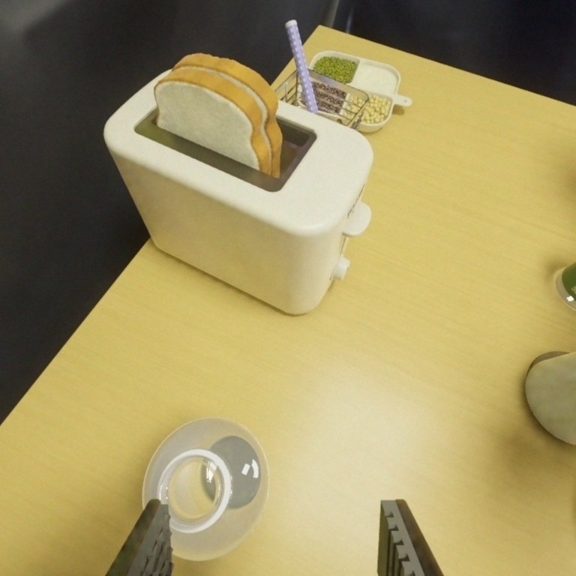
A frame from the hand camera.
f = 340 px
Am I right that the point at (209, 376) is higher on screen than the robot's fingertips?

Yes.

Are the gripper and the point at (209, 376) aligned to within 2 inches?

no

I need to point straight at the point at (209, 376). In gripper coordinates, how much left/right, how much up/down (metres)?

In the gripper frame, pointing the fingers straight at the point at (209, 376) calls for a shift of 0.082 metres left and 0.069 metres down.

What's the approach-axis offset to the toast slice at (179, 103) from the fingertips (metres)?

0.196 metres forward.

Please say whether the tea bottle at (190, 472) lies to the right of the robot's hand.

no

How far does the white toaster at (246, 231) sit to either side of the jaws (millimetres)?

Maybe 32 millimetres left.

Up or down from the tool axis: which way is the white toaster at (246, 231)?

In gripper coordinates, the vertical direction toward the white toaster at (246, 231) is up.

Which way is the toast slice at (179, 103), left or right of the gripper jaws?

That's left.

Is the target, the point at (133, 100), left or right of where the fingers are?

Should be left.

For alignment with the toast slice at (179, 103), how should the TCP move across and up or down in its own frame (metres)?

The alignment correction needed for the toast slice at (179, 103) in gripper coordinates is 0.080 metres left and 0.181 metres up.

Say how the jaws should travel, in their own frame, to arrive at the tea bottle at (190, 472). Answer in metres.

It's 0.071 metres left, 0.096 metres down and 0.147 metres forward in the gripper's frame.

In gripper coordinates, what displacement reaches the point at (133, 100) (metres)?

In the end effector's own frame, reaching the point at (133, 100) takes a move of 0.134 metres left, 0.200 metres up and 0.243 metres forward.

